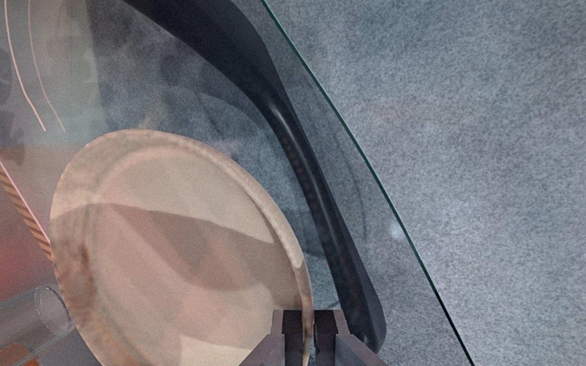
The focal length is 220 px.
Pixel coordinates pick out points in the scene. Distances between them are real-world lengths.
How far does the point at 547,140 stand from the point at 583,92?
0.260 ft

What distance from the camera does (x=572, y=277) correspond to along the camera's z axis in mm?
384

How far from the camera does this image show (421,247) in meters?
0.46

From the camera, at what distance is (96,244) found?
0.17m

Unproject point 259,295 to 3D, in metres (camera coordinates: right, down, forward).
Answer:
(-0.020, 0.067, 0.129)

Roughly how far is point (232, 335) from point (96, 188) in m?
0.14

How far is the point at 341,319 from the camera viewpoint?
0.338ft

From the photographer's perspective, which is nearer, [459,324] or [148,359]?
[148,359]

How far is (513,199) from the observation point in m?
0.39

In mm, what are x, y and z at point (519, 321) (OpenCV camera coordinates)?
(441, 271, 423)

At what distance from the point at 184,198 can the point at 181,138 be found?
0.149 ft

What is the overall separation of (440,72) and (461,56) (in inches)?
1.44

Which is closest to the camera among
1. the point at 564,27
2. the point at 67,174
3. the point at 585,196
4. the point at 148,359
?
the point at 67,174

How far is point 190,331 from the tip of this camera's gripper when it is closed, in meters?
0.10

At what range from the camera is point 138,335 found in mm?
176

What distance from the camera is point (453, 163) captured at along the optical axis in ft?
1.35

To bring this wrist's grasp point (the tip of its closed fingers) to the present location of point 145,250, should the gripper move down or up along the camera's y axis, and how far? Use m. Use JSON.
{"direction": "up", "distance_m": 0.024}

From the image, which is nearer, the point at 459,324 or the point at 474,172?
the point at 474,172

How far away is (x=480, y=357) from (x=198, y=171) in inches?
26.51

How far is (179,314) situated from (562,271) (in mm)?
612

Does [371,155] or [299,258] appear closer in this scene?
[299,258]

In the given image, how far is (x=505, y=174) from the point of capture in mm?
389

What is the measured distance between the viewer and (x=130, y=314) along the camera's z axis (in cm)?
17.4

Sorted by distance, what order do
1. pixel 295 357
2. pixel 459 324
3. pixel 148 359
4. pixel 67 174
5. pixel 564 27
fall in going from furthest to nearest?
1. pixel 459 324
2. pixel 564 27
3. pixel 148 359
4. pixel 67 174
5. pixel 295 357

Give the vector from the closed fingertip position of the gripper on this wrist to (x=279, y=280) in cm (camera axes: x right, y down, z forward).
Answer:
(-1.5, -1.7, 0.7)

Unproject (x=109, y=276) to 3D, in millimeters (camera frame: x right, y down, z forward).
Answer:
(-147, 75, 174)

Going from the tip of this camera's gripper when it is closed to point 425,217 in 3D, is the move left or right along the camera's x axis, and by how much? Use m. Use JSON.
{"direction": "right", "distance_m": 0.265}
